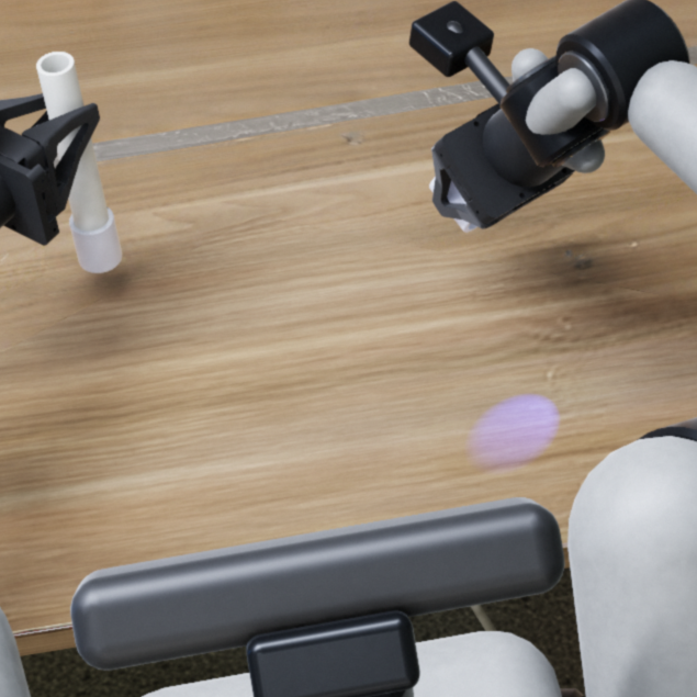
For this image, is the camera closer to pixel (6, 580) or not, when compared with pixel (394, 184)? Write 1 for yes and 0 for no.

1

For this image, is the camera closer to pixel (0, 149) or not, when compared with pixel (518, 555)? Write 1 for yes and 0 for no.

0

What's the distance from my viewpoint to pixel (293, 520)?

I'd say 136 cm.

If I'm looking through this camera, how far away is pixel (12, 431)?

About 143 cm from the camera.

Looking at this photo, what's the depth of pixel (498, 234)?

153 cm or so.

